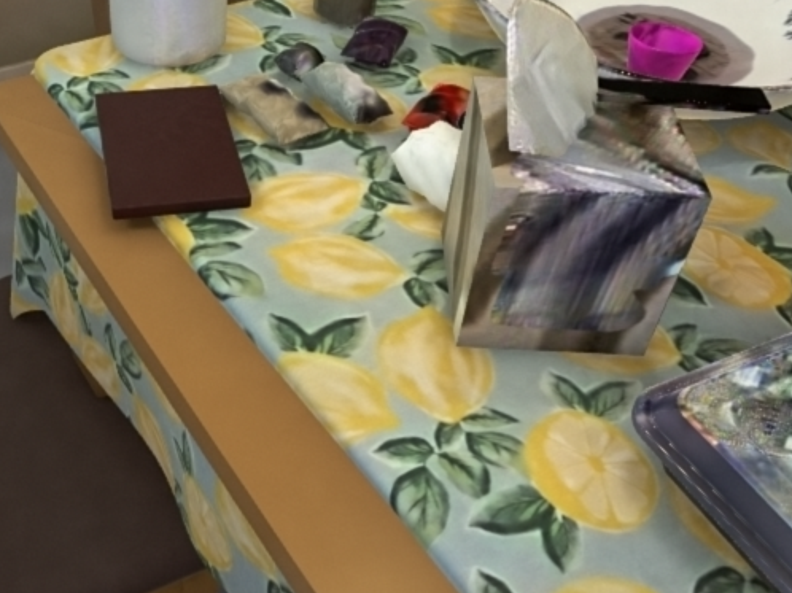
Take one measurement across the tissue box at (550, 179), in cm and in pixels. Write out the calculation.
True size ≈ 15.6 cm
Opposite edges: (456, 160), (705, 212)
Size in the image = √((705 − 456)² + (212 − 160)²) = 254 px
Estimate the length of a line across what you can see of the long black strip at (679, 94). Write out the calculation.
True size ≈ 10.5 cm
Opposite edges: (598, 88), (769, 101)
Size in the image = √((769 − 598)² + (101 − 88)²) = 171 px
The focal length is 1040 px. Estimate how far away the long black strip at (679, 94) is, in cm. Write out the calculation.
Depth = focal length × true size ÷ size in the image = 1040 × 10.5 ÷ 171 = 63.9 cm
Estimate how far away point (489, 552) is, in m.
0.546
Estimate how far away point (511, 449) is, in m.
0.589
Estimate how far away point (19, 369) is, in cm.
104.1
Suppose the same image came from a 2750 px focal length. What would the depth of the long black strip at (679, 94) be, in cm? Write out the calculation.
Depth = focal length × true size ÷ size in the image = 2750 × 10.5 ÷ 171 = 168.9 cm
